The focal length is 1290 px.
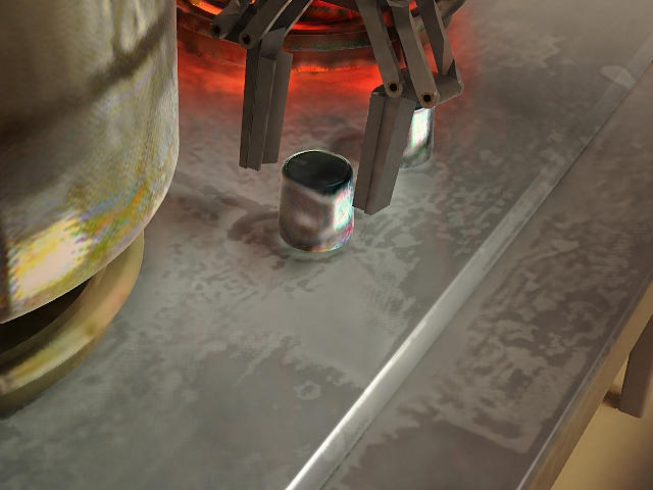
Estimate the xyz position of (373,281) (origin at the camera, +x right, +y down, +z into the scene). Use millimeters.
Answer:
(24, 18, 655)

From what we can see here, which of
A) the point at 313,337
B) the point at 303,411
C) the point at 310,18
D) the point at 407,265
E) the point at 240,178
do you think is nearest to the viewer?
the point at 303,411

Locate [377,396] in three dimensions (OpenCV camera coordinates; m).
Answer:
(0.023, 0.070, 0.592)

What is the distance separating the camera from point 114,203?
525mm

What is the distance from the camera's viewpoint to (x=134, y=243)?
0.628 metres

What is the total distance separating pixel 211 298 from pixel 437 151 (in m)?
0.186

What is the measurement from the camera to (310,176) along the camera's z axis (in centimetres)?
65.5

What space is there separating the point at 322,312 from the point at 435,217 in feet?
0.337

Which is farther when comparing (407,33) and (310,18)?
(310,18)

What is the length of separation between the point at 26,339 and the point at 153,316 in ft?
0.232

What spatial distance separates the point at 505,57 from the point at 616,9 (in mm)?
115

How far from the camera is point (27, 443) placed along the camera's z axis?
1.831 ft

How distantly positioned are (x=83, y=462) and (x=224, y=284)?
0.443ft

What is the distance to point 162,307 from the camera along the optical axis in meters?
0.634

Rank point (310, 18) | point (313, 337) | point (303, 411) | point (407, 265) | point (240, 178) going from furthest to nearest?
point (310, 18) → point (240, 178) → point (407, 265) → point (313, 337) → point (303, 411)

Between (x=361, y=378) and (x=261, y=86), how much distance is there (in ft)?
0.539

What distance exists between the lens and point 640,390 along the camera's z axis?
1.689m

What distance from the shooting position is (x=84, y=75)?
1.566 ft

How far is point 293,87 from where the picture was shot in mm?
812

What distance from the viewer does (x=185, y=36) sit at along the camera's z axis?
85.0cm

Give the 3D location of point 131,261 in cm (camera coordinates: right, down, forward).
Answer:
(-9.4, 0.8, 61.7)

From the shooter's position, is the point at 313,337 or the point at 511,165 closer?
the point at 313,337
